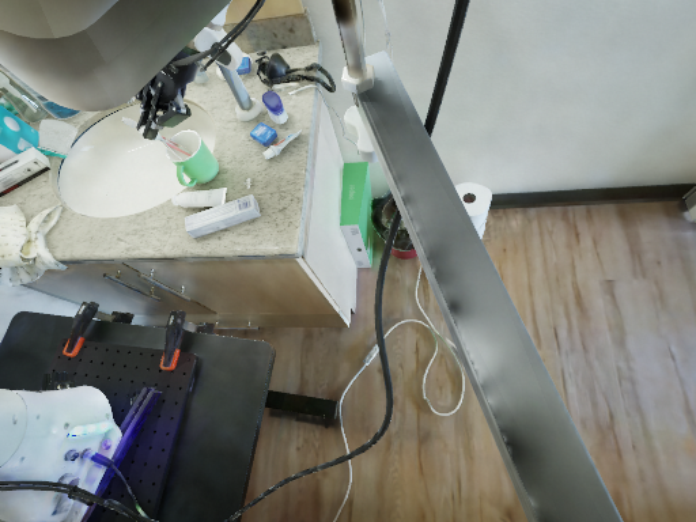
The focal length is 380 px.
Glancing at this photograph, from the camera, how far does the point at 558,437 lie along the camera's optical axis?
104mm

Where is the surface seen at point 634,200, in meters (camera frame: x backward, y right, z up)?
(-1.513, 1.130, 0.239)

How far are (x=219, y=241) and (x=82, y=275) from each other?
1.568ft

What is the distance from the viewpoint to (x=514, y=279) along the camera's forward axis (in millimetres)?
1485

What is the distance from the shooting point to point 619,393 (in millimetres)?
1280

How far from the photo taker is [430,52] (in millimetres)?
958

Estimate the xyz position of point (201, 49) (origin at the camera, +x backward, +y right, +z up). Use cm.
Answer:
(-56.9, -21.7, 31.4)

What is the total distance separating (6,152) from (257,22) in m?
0.66

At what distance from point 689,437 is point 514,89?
1.20m

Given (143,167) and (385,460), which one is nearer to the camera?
(143,167)

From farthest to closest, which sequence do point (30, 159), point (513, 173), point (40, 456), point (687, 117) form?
point (513, 173)
point (687, 117)
point (30, 159)
point (40, 456)

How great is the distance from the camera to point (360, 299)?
1560mm

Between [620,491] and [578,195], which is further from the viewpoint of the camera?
[578,195]

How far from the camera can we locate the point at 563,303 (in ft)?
4.66

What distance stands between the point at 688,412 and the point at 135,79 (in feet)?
5.57

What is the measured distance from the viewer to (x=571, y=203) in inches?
61.16

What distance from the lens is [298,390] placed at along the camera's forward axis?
57.64 inches
